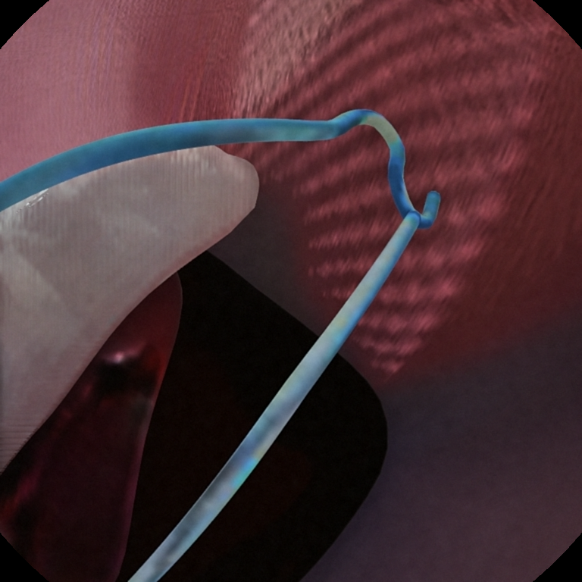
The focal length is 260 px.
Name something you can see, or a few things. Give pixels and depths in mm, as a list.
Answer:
- light blue hanger [207, 505]: 37 mm

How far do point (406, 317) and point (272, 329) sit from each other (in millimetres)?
80

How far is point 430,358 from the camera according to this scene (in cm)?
10.9

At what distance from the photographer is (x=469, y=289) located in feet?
0.290

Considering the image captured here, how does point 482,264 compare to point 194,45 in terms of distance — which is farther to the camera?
point 194,45

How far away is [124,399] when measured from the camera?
0.272 ft

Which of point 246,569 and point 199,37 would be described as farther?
point 199,37

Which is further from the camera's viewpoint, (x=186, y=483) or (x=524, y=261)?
(x=186, y=483)

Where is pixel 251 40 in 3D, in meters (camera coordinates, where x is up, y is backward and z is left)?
(0.150, -0.103, 0.023)

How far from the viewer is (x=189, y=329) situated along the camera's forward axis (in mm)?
143

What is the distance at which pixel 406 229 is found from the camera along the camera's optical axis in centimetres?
6.9

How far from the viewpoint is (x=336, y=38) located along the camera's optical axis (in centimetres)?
7.9

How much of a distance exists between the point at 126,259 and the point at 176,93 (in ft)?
0.467

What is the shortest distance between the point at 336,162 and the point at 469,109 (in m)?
0.067

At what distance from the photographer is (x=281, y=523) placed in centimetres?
8.1

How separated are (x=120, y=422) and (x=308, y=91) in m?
0.170

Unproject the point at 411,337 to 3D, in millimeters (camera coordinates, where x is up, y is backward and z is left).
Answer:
(-24, -121, -61)

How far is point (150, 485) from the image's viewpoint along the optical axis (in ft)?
0.259
